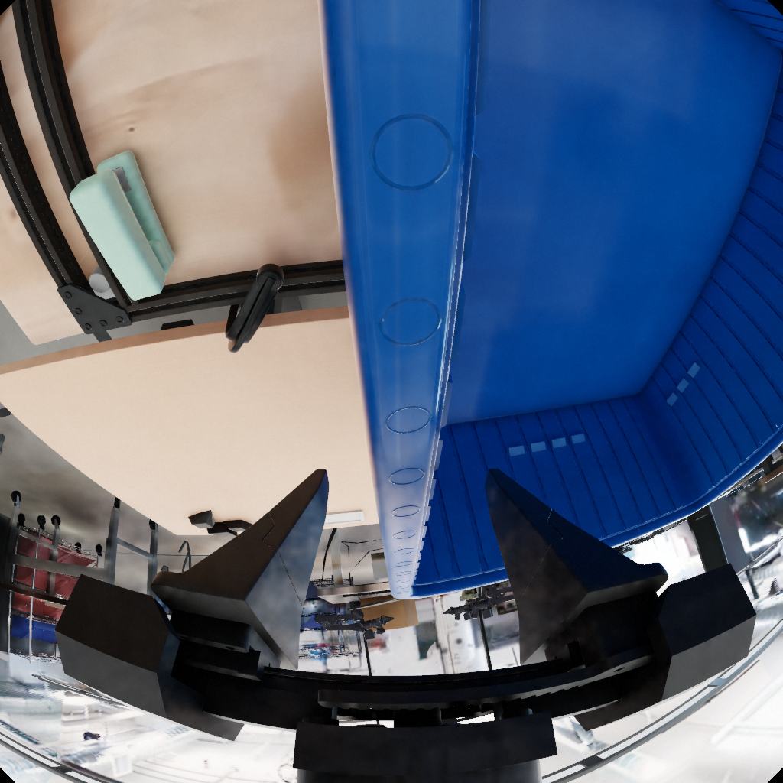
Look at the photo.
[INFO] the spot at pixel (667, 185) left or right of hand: Right
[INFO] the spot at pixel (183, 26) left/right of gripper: Left
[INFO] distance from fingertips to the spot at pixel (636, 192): 30 centimeters
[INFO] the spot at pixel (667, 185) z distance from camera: 23 centimeters
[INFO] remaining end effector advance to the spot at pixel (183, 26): 12 centimeters
